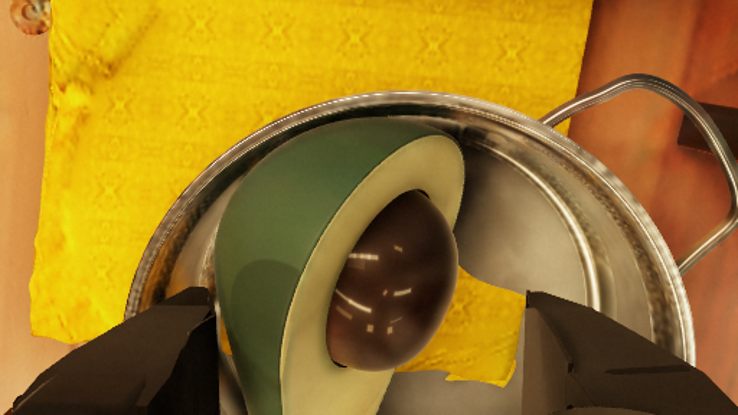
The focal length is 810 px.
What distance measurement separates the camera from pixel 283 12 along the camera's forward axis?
0.159m

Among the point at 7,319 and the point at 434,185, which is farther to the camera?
the point at 7,319

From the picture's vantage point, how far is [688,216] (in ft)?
0.561

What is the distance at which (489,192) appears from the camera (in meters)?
0.162

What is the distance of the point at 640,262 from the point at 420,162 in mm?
43

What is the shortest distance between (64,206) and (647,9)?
0.125m

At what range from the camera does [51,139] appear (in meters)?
0.167

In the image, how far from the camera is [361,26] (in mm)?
159

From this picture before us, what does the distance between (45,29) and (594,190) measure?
0.113 m

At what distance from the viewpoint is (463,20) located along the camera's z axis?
15.8 cm

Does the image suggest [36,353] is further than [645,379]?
Yes

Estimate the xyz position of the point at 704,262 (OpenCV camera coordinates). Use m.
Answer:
(0.071, 0.012, 0.173)

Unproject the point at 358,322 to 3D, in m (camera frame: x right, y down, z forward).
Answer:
(-0.002, 0.018, 0.128)

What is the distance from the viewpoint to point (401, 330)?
0.423 ft

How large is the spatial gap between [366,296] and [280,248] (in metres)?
0.017

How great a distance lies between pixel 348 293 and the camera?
12.6cm

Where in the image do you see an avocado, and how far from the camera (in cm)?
(343,221), 11.8 cm
